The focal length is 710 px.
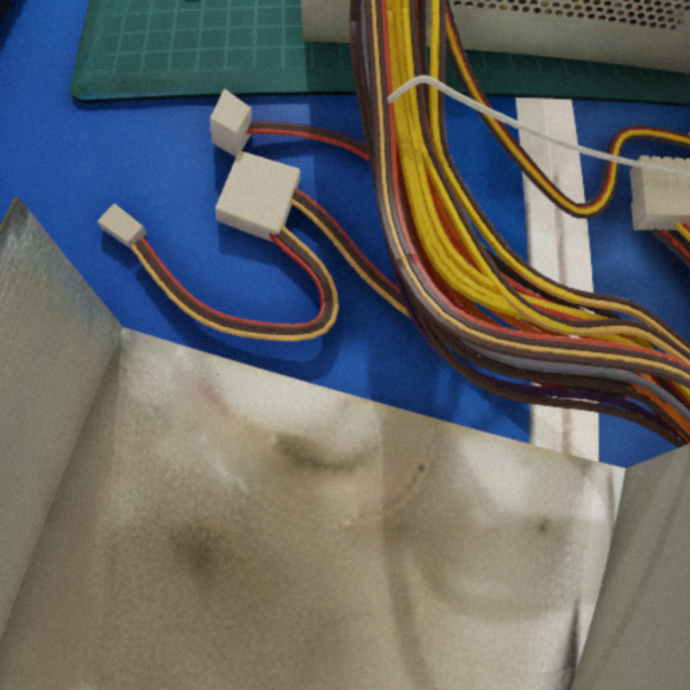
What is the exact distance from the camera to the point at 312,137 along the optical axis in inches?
8.36

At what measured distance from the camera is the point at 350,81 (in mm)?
221

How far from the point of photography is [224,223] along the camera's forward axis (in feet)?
0.673

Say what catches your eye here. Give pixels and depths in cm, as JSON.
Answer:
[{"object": "bent grey metal cover", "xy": [200, 661], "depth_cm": 16.7}]

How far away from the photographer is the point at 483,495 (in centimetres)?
18.2

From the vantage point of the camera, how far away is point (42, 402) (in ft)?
0.515

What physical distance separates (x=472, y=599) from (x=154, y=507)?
0.282ft

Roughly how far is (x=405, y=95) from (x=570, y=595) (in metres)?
0.133

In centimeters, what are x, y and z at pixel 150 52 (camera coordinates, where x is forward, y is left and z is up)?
(22.4, 6.6, 10.1)

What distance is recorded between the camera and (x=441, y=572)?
0.577ft

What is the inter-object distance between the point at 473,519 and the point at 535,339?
0.234ft

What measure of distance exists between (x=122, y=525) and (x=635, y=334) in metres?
0.135

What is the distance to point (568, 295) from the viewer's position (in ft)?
0.505

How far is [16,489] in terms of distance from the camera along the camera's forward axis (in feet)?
0.510

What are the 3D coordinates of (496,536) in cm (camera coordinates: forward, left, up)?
(17.9, -4.0, -5.0)
